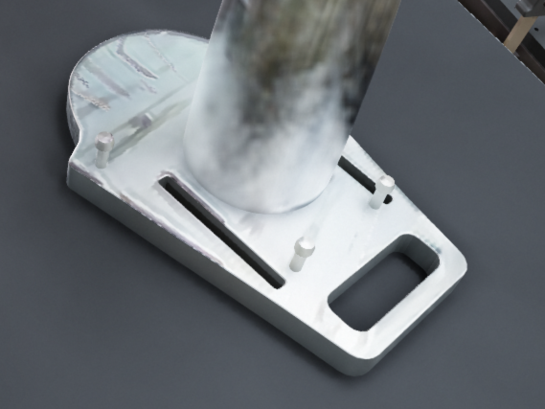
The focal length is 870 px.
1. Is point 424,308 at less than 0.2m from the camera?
Nope
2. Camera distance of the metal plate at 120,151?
The camera is separated from the metal plate at 120,151 by 0.531m.
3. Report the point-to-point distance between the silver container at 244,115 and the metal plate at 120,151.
The segment joining the silver container at 244,115 and the metal plate at 120,151 has a length of 0.099m.
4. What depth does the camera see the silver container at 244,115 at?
The silver container at 244,115 has a depth from the camera of 0.472m.
